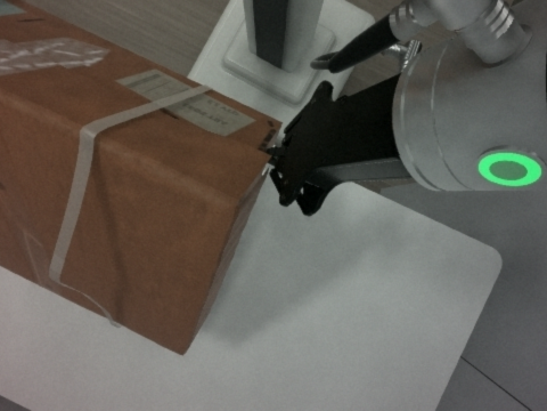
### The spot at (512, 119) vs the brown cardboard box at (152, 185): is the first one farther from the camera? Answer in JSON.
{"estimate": false}

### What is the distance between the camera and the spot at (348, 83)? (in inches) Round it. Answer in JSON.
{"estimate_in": 48}

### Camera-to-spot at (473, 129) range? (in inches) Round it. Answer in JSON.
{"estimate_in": 3}

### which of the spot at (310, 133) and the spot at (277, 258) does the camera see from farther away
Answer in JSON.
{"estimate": "spot at (277, 258)"}

